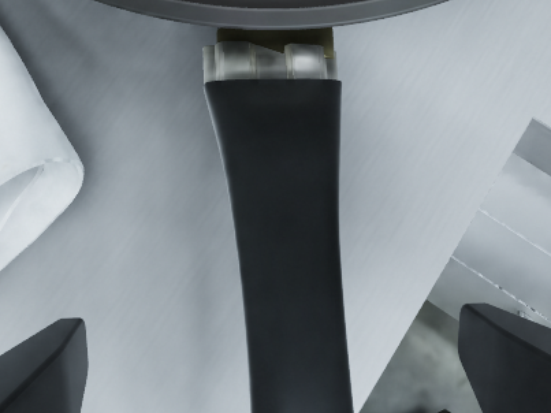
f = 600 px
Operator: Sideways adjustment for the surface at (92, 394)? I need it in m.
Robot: 0.053 metres to the left
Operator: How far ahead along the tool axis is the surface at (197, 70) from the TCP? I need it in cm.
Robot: about 14.1 centimetres
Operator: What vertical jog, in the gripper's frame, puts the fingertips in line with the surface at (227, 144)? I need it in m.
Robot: 0.021 metres up
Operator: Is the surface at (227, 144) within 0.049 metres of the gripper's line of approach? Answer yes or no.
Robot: yes
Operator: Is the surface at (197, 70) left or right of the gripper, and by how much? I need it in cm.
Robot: 1.6 centimetres to the left
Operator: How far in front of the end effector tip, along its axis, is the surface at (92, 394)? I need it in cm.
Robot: about 9.4 centimetres
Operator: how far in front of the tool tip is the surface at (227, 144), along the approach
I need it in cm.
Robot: about 6.4 centimetres
